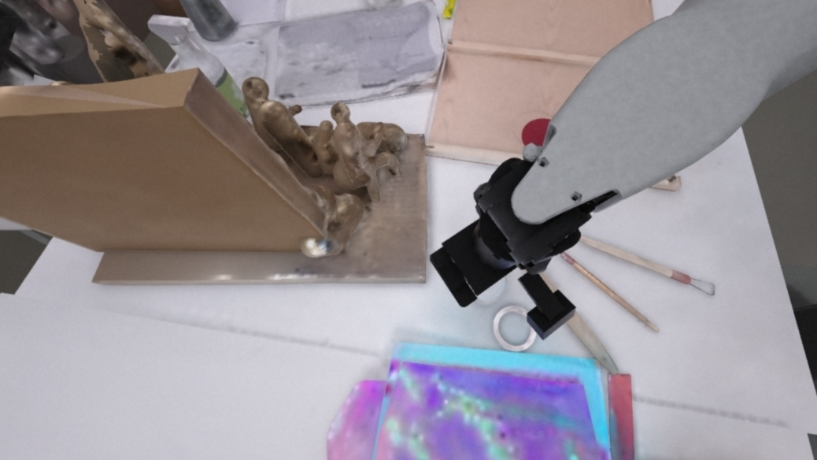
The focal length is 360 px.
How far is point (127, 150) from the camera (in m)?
0.315
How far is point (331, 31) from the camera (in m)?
0.802
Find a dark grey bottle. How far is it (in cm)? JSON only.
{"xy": [219, 29], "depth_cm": 81.5}
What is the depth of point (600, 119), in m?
0.232
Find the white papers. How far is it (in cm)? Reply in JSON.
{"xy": [316, 50], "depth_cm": 78.8}
